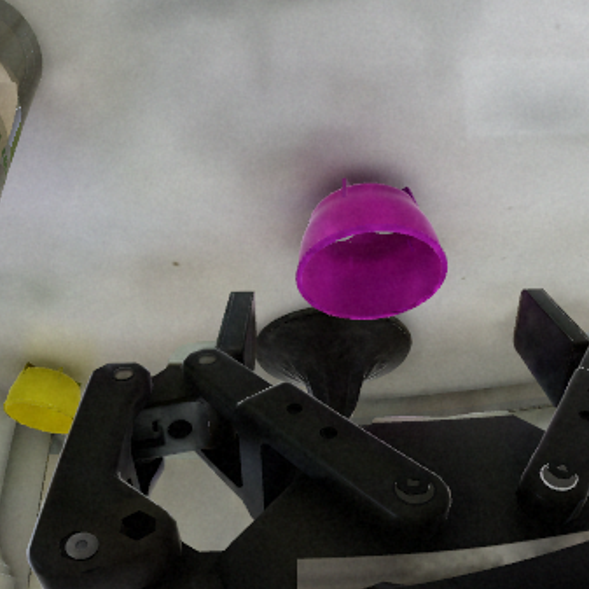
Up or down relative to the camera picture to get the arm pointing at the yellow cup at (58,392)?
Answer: down
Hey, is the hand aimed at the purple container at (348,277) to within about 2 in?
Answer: yes
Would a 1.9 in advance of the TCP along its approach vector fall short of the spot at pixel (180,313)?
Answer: yes
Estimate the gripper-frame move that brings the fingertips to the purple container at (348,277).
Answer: 0.2 in to the left; 0.6 in down; 2.3 in forward
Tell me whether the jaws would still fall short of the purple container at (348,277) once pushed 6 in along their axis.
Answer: no
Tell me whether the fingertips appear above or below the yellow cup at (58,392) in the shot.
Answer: above
